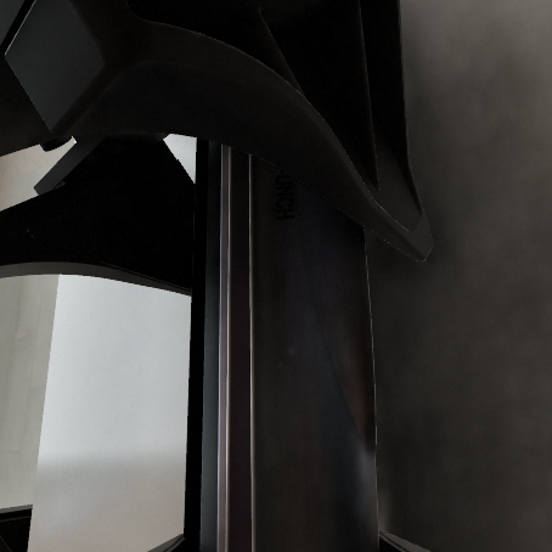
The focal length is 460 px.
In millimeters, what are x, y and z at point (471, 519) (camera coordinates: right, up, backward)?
(56, -69, -133)

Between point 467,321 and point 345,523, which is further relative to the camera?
point 467,321

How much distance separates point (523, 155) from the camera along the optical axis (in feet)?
0.469

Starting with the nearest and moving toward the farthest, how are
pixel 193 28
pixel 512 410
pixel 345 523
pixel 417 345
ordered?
pixel 193 28 → pixel 345 523 → pixel 512 410 → pixel 417 345

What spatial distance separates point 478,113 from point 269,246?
0.285 feet

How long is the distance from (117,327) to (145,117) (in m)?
0.240

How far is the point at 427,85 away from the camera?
0.561ft

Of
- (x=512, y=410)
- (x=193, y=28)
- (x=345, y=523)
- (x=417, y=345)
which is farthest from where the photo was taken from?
(x=417, y=345)

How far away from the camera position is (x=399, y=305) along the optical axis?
0.161 m

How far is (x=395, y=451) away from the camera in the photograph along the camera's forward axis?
152 mm

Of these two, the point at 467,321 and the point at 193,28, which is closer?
the point at 193,28

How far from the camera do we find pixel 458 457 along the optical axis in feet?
0.454

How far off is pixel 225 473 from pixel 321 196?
75 mm

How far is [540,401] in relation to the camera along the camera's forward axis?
0.127m

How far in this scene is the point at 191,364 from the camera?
0.499 ft

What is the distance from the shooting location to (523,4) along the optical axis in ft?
0.500

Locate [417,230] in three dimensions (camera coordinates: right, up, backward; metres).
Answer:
(0.043, 0.014, -0.138)

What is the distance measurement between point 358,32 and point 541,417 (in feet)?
0.364

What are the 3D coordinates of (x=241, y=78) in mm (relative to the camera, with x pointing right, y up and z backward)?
(-5, 29, -66)

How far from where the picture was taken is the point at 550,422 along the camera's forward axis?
12.5 centimetres

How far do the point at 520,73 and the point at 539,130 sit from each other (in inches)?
0.88
